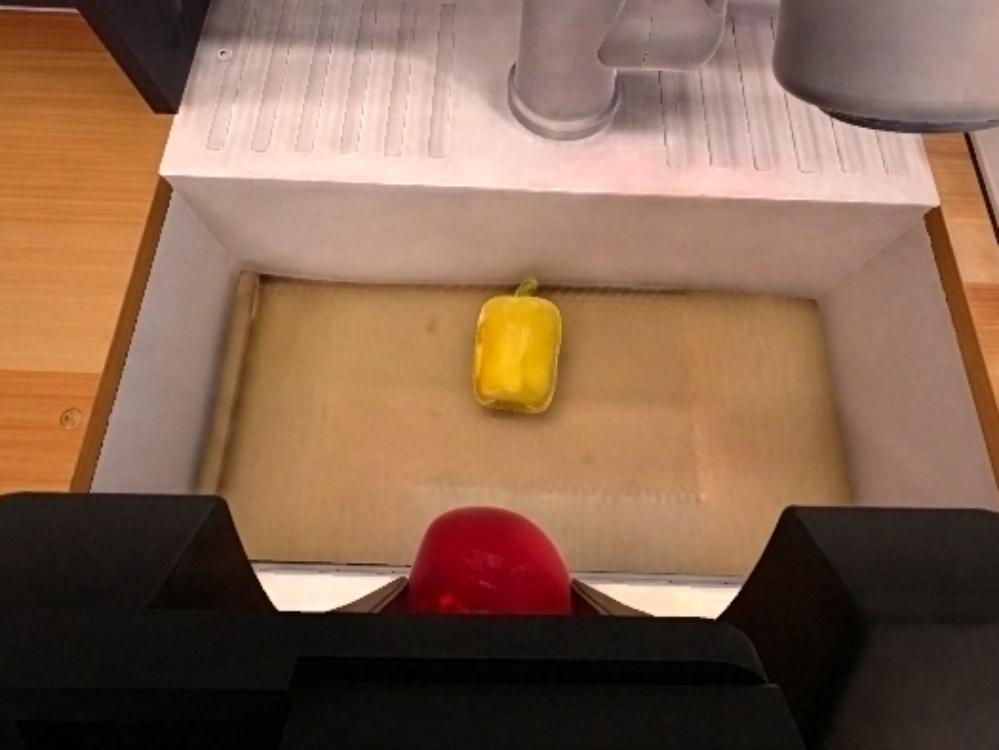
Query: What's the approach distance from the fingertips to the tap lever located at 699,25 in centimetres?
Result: 13.0 cm.
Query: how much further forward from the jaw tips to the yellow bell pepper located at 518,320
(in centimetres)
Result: 14.9 cm.
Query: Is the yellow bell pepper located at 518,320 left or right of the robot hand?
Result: Right.
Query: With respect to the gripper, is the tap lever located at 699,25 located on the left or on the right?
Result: Right.
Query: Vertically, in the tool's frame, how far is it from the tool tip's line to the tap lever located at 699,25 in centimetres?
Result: Up 12.6 cm.
